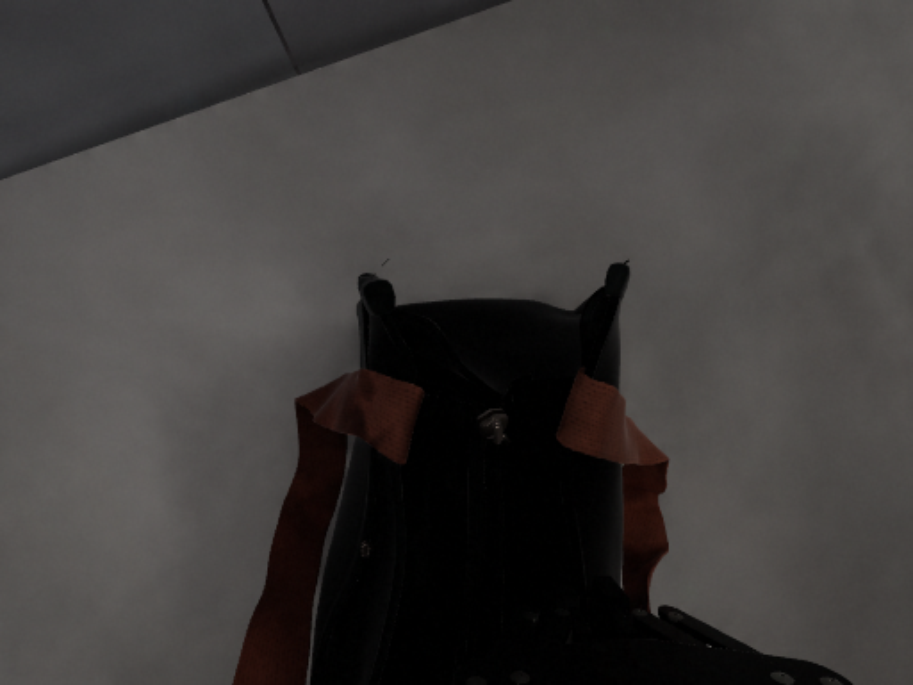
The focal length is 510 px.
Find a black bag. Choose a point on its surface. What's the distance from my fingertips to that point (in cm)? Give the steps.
Where the fingertips would meet: pixel (577, 601), depth ≈ 18.0 cm
Black bag: pixel (498, 471), depth ≈ 17.8 cm
Forward = object depth − fingertip depth = 17.8 − 18.0 = -0.2 cm
Right of the fingertips ≈ -2.8 cm
Down from the fingertips ≈ -4.6 cm
Total distance = √(forward² + right² + down²) = √((-0.2)² + (-2.8)² + (-4.6)²) = 5.4 cm
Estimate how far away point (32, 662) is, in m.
0.342
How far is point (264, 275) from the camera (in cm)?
37.2
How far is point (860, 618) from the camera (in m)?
0.355
